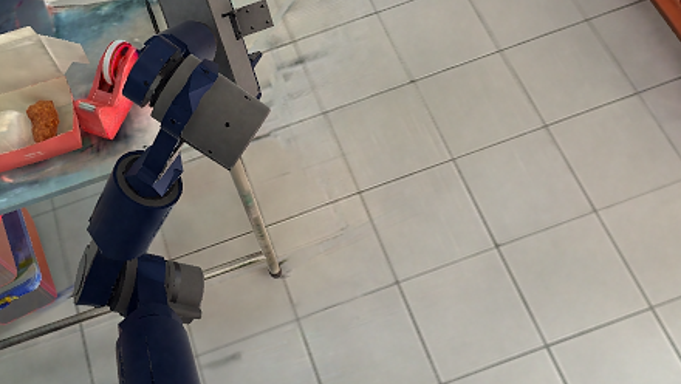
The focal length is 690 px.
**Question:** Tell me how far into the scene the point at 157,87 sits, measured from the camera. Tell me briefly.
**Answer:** Close to 475 mm.

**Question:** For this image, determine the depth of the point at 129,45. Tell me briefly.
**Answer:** Somewhere near 1213 mm.

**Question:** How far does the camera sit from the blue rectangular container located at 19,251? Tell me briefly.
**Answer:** Somewhere near 1788 mm.

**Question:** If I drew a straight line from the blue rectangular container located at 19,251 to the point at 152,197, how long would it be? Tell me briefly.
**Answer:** They're about 1429 mm apart.

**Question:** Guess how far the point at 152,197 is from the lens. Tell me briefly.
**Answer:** That's 554 mm.

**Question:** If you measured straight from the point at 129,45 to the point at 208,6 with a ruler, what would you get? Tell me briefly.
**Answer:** It comes to 669 mm.

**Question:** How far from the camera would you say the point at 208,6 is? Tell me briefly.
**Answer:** Depth: 604 mm.

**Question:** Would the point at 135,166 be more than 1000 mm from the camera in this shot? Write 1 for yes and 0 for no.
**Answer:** 0

